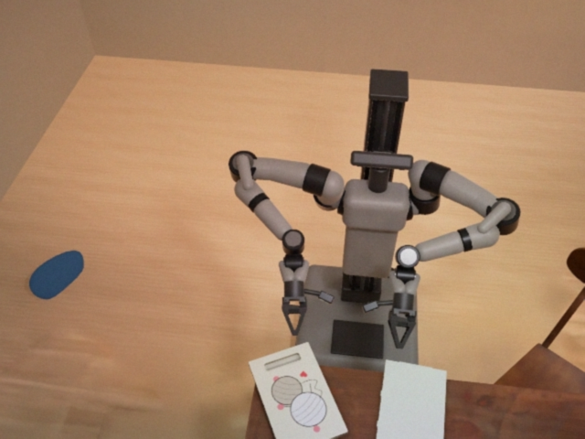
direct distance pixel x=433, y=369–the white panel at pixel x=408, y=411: 0.14 meters.
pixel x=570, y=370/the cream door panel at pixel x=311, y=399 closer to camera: The cream door panel at pixel x=311, y=399.
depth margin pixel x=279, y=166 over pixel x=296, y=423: 0.24 meters.
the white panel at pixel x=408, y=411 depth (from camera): 1.53 meters.
